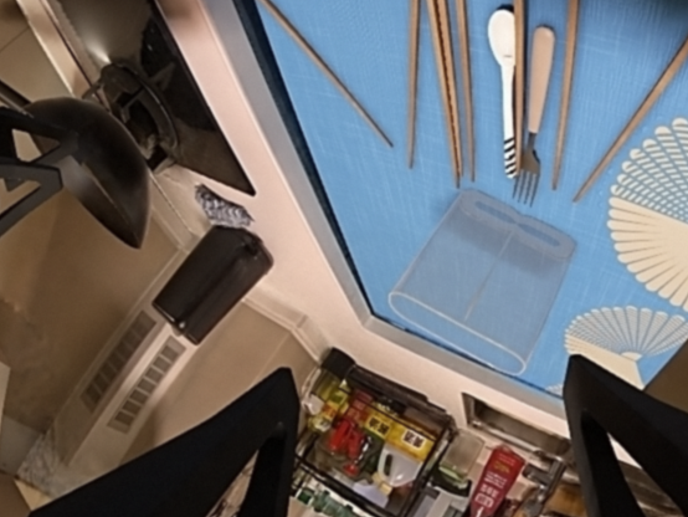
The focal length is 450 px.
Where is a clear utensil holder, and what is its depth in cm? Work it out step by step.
Pixel: (466, 264)
Edges: (450, 344), (517, 211)
Span in pixels = √((517 − 450)² + (344 − 211)²) = 149 px
Physical span ≈ 15.3 cm
Depth = focal length × physical span ÷ span in pixels = 450 × 15.3 ÷ 149 = 46.2 cm
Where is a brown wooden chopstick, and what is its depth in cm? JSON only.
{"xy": [571, 30], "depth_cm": 26.9}
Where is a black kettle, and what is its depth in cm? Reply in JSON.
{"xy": [204, 279], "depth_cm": 77.9}
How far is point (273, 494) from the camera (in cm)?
9.1
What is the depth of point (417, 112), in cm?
42.7
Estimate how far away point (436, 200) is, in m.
0.527
